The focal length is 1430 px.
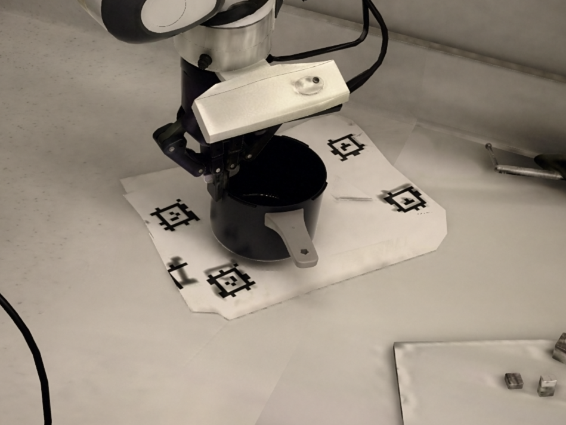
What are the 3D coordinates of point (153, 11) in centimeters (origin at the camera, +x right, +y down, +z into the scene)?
(-10.1, -15.7, 112.0)

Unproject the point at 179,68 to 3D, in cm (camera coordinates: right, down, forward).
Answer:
(-12.2, -16.9, 168.1)

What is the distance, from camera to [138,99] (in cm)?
162.9

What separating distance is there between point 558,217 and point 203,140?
1.388ft

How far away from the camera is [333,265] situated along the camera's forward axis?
56.38 inches

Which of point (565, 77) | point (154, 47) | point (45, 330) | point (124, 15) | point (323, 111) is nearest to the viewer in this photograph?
point (124, 15)

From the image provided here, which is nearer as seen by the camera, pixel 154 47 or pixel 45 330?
pixel 45 330

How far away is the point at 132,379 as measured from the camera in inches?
51.26

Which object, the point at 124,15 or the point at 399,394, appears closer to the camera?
the point at 124,15

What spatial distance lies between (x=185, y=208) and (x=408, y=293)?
25.1cm

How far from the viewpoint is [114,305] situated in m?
1.37

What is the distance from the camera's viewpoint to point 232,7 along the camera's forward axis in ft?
3.89

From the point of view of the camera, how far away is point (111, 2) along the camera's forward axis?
110.8 centimetres

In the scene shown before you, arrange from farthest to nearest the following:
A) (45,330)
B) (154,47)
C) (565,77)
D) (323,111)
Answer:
(154,47), (565,77), (45,330), (323,111)

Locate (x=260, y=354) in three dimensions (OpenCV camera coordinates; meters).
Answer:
(-0.021, 0.133, 1.335)

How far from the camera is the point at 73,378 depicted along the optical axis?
51.13 inches

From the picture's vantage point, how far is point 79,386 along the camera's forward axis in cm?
129.2

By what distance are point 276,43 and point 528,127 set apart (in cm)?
30.0

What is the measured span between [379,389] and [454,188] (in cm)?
31.1

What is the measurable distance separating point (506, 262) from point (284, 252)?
0.764ft

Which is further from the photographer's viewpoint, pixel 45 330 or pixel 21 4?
pixel 21 4

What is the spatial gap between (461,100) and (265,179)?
0.859 ft

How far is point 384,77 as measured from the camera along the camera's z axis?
1.61 meters
